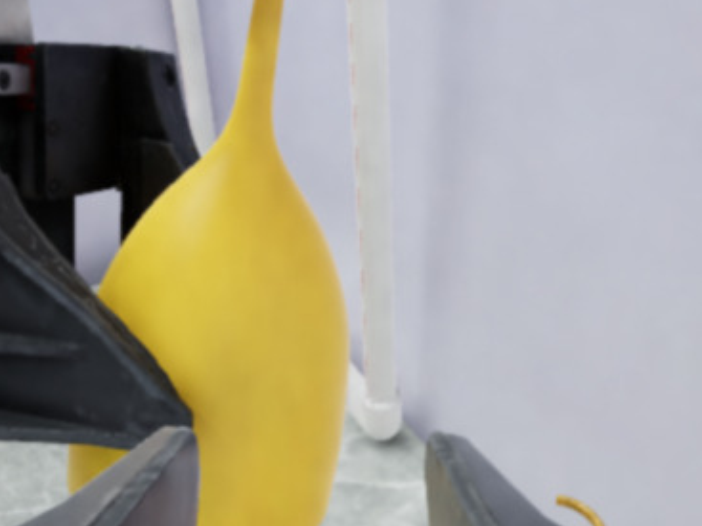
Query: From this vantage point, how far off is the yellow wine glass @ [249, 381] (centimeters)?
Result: The photo places the yellow wine glass @ [249, 381] at a depth of 24.0 cm.
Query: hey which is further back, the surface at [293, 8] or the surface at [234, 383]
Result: As for the surface at [293, 8] and the surface at [234, 383], the farther away is the surface at [293, 8].
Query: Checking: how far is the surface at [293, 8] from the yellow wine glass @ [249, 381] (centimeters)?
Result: Going straight from the surface at [293, 8] to the yellow wine glass @ [249, 381] covers 63.0 cm.
